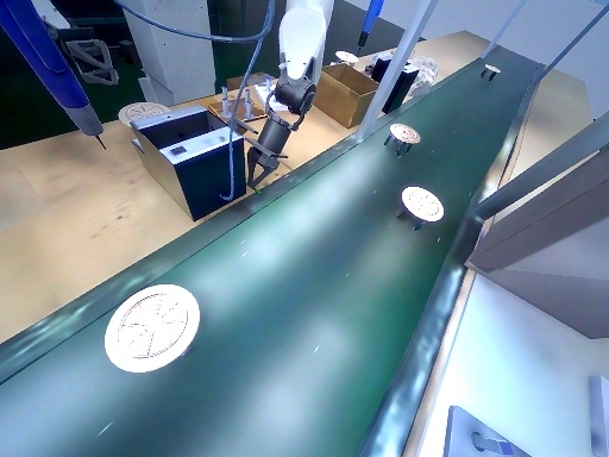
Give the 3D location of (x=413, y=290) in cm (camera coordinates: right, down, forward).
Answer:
(23.1, 13.3, 46.3)

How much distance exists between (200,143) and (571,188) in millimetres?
662

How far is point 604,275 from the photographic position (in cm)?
37.0

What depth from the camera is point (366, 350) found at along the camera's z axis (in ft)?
1.24

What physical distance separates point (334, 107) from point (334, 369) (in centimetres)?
77.4

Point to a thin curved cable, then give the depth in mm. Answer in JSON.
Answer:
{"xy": [150, 22], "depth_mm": 275}

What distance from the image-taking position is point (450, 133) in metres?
0.92

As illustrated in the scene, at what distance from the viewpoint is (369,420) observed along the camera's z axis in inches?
12.80

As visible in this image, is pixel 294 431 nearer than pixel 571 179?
Yes

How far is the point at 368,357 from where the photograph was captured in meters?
0.37

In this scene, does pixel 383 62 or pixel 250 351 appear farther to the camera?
pixel 383 62

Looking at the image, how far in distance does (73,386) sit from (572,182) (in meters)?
0.88

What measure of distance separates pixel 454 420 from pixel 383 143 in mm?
739

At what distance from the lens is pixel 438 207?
53.8 cm

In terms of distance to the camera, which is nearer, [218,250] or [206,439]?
[206,439]

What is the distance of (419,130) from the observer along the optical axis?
0.88m

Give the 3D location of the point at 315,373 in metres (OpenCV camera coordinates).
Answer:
(0.018, 0.229, 0.345)

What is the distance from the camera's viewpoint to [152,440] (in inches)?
10.65
